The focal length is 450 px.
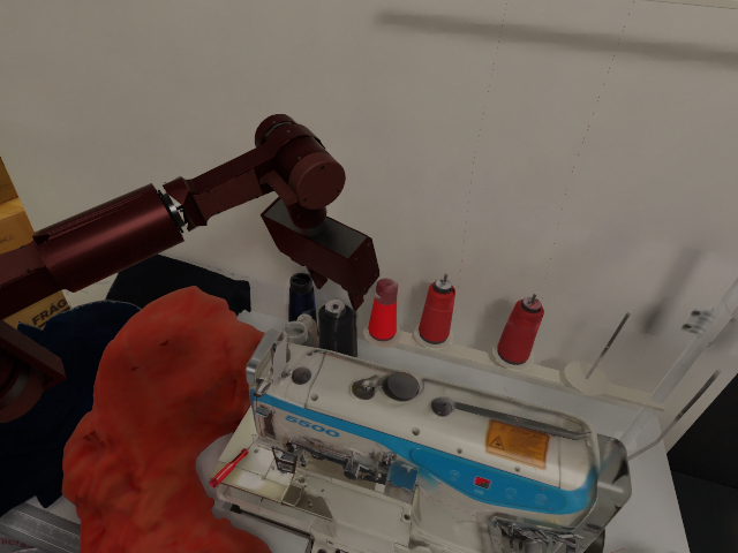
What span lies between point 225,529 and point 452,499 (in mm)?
357

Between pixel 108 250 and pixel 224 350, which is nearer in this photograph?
pixel 108 250

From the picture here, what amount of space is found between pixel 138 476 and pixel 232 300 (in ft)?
1.311

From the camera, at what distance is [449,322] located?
0.784 meters

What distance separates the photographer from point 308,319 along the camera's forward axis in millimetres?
881

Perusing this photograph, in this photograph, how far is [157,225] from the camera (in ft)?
1.286

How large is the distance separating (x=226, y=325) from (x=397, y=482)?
45.8cm

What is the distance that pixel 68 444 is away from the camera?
2.354 feet

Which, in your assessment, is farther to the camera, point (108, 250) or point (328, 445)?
point (328, 445)

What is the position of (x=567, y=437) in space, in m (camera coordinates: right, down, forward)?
(0.214, 0.173, 0.484)

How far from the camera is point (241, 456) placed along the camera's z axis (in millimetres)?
666

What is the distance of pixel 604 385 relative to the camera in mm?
759

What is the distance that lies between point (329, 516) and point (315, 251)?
0.365 metres

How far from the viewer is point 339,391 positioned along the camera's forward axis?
0.520 metres

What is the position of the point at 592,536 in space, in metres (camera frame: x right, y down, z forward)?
(0.252, 0.293, 0.507)

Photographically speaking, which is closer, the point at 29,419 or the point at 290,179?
the point at 290,179

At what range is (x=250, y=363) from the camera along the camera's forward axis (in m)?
0.477
